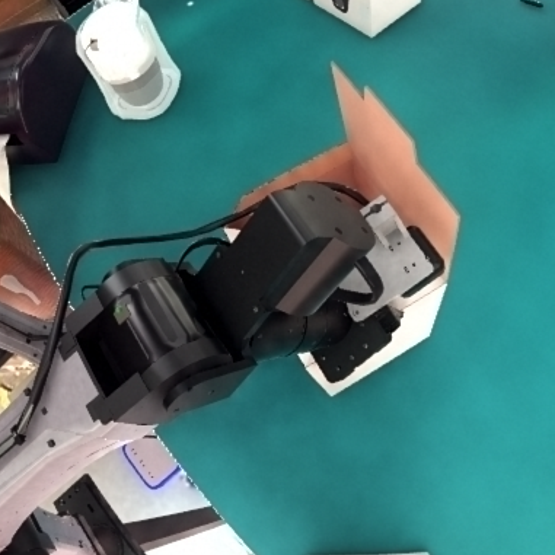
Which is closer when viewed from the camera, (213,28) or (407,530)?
(407,530)

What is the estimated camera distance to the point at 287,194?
27.6cm

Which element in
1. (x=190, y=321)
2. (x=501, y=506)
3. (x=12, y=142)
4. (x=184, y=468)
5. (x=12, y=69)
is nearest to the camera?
(x=190, y=321)

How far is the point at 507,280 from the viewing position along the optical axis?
0.726 metres

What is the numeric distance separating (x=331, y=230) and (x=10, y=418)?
0.216m

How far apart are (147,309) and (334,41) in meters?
0.842

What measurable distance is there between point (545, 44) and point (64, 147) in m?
0.973

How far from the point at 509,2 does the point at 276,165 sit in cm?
61.8

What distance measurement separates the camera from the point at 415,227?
0.373 m

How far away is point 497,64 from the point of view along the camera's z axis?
86.4 centimetres

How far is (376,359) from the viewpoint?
608 millimetres

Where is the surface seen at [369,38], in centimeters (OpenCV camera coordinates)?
(16.6, -46.3, 93.2)

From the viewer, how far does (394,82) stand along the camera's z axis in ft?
2.904

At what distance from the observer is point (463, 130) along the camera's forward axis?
32.53 inches

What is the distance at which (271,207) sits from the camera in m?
0.271

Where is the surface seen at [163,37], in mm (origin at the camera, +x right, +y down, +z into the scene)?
(-258, -506, 1032)

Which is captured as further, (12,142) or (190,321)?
(12,142)

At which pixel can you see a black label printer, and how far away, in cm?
(29,107), 83.9 cm
